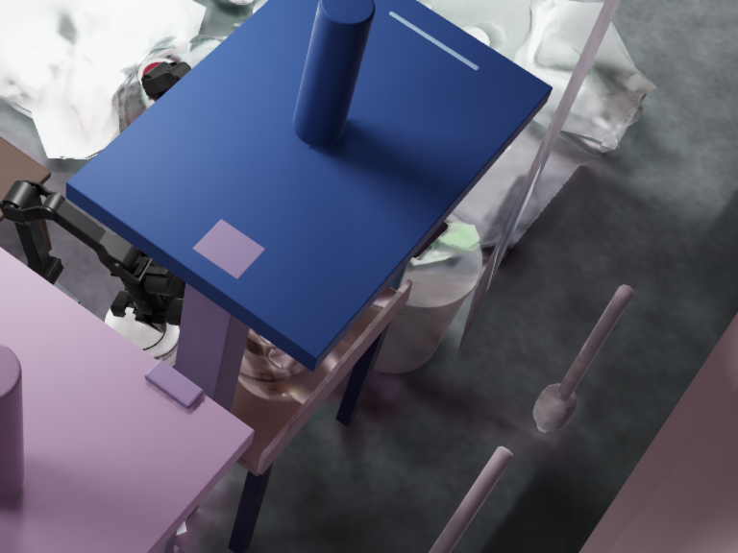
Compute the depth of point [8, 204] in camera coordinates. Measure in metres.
approx. 3.2 m
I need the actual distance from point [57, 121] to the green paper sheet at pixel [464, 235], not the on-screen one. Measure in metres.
approx. 1.3 m
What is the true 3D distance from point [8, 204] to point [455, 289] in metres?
approx. 1.3 m
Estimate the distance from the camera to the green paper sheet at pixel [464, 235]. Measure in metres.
approx. 4.1 m
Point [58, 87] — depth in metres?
approx. 4.4 m
